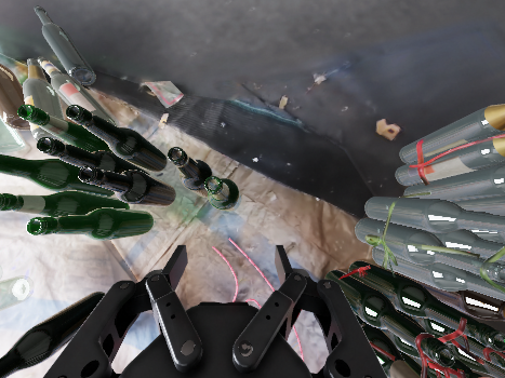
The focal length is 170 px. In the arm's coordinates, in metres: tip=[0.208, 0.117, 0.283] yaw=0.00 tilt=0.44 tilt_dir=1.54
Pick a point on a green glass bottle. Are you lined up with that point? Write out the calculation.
Green glass bottle: pixel (231, 201)
Where the gripper would land: (237, 224)
Offset right in the image: about -0.009 m
Offset up in the image: about 0.057 m
Image right, in the arm's axes = (cos(yaw), sin(yaw)) = (cos(0.00), sin(0.00)) = (1.000, 0.000)
Image up, in the arm's axes = (-sin(yaw), cos(yaw)) = (0.000, 1.000)
Move = offset right * image right + offset up * image up = -0.009 * (1.000, 0.000) + 0.057 * (0.000, 1.000) = (-0.009, 0.057) m
Goal = tip + move = (0.208, 0.117) + (-0.009, 0.057) = (0.199, 0.174) m
Distance to move = sqrt((-0.009)^2 + 0.057^2) = 0.058 m
Lined up (within 0.02 m)? 0.058 >= 0.02, so no
